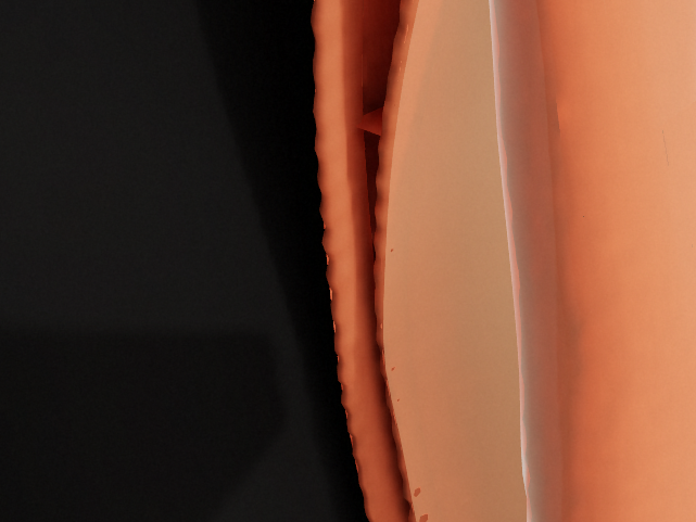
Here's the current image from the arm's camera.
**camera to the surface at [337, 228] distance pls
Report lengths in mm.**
127

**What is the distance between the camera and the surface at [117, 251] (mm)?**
128

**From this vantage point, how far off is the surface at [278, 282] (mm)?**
138

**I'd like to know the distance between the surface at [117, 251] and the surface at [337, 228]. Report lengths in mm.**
18

